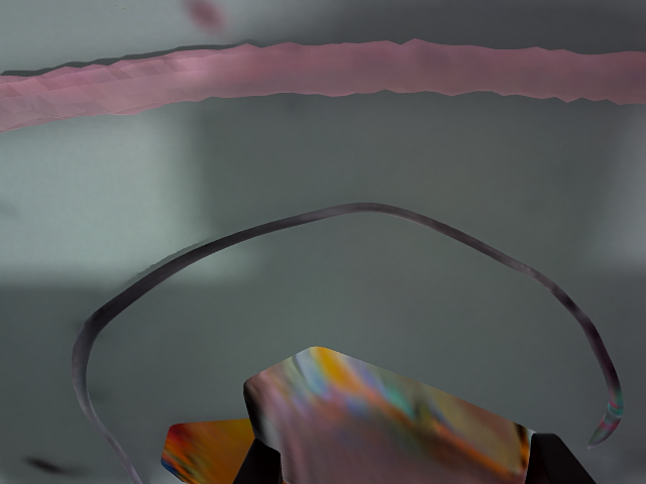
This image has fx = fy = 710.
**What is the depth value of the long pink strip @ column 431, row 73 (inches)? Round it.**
Approx. 4 in

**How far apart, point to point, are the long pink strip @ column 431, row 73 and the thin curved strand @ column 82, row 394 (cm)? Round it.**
Approx. 10 cm

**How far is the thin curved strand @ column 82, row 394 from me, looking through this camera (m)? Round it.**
Approx. 0.15 m

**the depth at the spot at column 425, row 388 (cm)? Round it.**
Approx. 11 cm

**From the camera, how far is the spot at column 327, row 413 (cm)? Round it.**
Approx. 10 cm

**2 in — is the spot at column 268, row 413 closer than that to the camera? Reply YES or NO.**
NO

